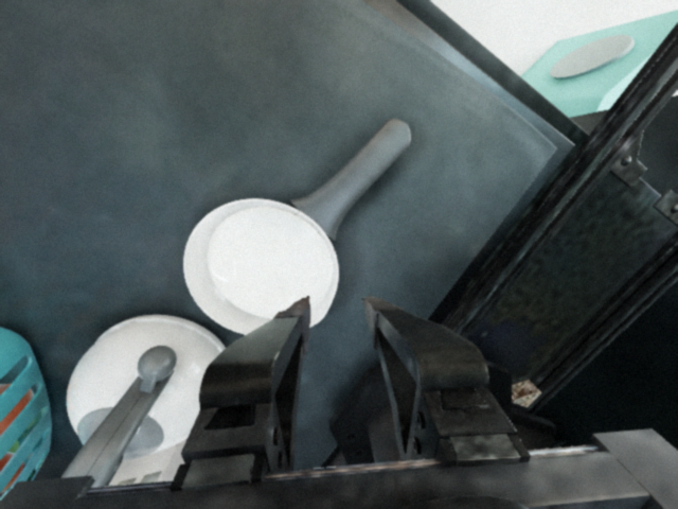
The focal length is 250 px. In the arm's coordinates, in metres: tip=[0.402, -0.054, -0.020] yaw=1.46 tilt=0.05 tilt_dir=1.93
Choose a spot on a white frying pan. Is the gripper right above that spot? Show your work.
White frying pan: at (350, 182)
Where the gripper would land: (330, 265)
Gap right in the image ≈ 0.016 m
Gap up in the image ≈ 0.062 m
Image right, in the arm's axes = (cos(yaw), sin(yaw)) = (cos(1.46), sin(1.46)) = (0.111, 0.994)
Image up, in the arm's axes = (-sin(yaw), cos(yaw)) = (-0.994, 0.111)
Move = gap right × image right + gap up × image up = 0.016 × (0.111, 0.994) + 0.062 × (-0.994, 0.111) = (-0.060, 0.023) m
Target = tip + move = (0.402, -0.054) + (-0.060, 0.023) = (0.342, -0.031) m
Distance to move = √((-0.060)² + 0.023²) = 0.064 m
Lined up (within 0.02 m)? 0.064 ≥ 0.02, so no
